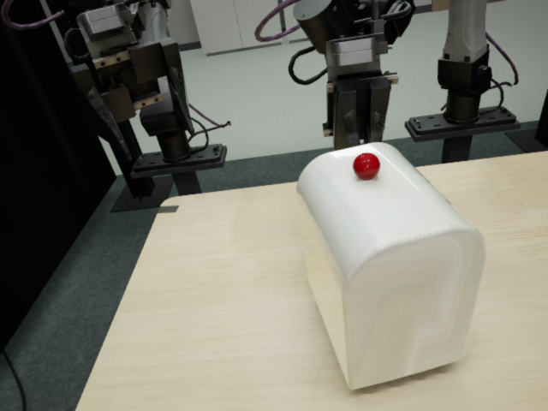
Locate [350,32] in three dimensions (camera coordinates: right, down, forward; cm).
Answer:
(9.4, -21.1, 47.1)

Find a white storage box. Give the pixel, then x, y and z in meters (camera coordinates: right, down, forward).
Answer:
(411, 254), at (0.105, 0.038, 0.294)

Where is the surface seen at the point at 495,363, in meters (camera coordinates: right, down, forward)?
(0.238, 0.170, 0.416)

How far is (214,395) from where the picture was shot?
43.4 centimetres

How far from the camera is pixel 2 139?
132.4 centimetres

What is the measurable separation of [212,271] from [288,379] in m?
0.217

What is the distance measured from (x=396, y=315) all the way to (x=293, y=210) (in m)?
0.373

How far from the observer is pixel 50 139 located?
155.0 cm

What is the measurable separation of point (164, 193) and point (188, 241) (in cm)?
148.7

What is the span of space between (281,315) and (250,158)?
1814mm

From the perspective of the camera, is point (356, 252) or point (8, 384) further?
point (8, 384)

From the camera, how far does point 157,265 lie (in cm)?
62.5

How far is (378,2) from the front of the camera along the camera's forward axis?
0.383 m

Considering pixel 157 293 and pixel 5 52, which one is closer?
pixel 157 293

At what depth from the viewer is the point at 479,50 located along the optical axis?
0.690 meters

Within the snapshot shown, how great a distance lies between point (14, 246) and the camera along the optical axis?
1.343 metres

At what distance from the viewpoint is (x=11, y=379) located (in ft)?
4.201

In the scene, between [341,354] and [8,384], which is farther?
[8,384]
